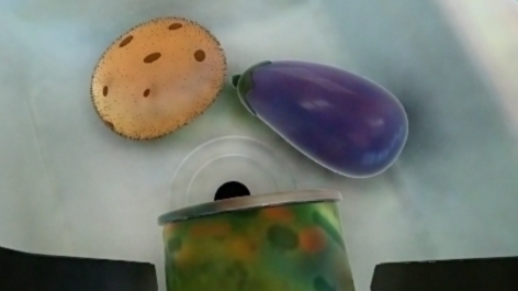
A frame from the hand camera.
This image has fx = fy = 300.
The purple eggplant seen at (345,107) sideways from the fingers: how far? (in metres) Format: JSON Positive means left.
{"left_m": -0.030}
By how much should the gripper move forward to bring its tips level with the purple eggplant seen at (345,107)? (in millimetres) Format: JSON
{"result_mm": 31}
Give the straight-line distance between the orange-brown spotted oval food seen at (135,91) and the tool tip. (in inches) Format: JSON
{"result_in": 3.3}
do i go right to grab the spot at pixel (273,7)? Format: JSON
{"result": true}
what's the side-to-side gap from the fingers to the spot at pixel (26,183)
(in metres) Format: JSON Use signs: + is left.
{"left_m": 0.096}
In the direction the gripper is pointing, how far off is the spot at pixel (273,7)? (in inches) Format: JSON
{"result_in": 4.1}
